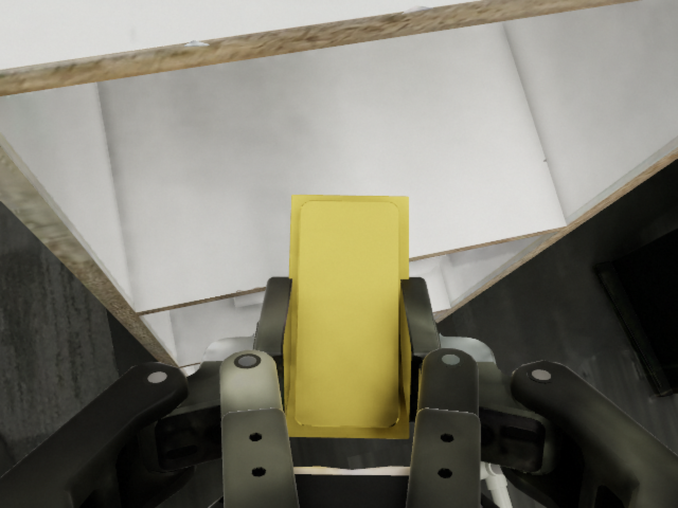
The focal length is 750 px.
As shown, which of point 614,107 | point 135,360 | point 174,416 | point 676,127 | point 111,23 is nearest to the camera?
point 174,416

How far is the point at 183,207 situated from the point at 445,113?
188 millimetres

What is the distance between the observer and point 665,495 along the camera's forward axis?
0.413ft

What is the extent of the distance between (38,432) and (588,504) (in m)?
1.494

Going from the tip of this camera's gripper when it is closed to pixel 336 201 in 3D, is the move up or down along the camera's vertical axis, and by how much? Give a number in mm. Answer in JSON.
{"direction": "up", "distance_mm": 29}

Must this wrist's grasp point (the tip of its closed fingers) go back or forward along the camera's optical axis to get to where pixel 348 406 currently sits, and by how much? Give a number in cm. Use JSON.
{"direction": "back", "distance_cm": 2.0}

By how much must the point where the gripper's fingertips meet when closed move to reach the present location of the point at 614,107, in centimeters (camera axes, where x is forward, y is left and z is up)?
(21.3, -15.3, 9.7)

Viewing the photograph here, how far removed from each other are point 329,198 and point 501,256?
445 millimetres

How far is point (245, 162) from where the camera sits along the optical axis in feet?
1.605

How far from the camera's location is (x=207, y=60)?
18.9cm

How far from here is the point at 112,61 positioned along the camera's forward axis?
18.0cm

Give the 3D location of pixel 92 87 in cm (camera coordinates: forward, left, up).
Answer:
(46.4, 15.2, 10.3)

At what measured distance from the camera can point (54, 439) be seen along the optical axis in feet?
0.455

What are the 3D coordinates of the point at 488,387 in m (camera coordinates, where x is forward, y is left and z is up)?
(0.162, -0.032, -0.029)

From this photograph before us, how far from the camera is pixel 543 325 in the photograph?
1.641 metres

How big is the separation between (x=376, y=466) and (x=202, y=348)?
0.869 metres

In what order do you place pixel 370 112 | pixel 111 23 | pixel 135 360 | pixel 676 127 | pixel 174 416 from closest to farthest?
pixel 174 416, pixel 111 23, pixel 676 127, pixel 370 112, pixel 135 360

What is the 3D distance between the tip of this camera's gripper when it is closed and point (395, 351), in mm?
24

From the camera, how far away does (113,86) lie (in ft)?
1.615

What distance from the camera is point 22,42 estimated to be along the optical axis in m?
0.174

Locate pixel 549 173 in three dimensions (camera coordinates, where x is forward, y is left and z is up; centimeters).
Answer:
(51.2, -14.4, 5.5)

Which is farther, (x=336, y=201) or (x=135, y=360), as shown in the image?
(x=135, y=360)

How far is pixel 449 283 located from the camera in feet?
2.556

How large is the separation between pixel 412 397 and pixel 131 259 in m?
0.325

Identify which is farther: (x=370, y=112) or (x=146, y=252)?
(x=370, y=112)

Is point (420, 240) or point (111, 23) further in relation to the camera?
point (420, 240)

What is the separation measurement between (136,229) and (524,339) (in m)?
1.290
